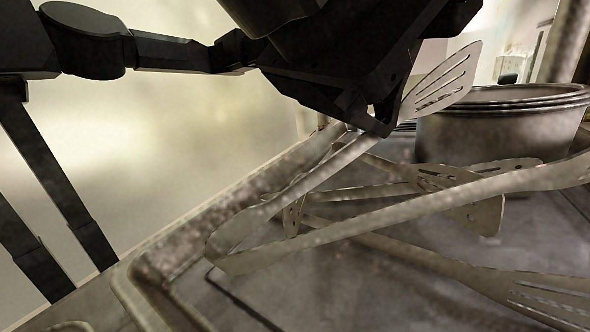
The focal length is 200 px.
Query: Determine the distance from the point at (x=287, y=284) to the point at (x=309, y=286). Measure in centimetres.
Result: 1.9cm.
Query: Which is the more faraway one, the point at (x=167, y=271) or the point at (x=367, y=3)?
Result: The point at (x=167, y=271).
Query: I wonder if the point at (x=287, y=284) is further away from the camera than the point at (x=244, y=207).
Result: No.
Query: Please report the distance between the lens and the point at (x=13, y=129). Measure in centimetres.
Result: 37.0cm.
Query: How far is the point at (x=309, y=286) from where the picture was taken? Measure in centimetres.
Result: 16.5cm.
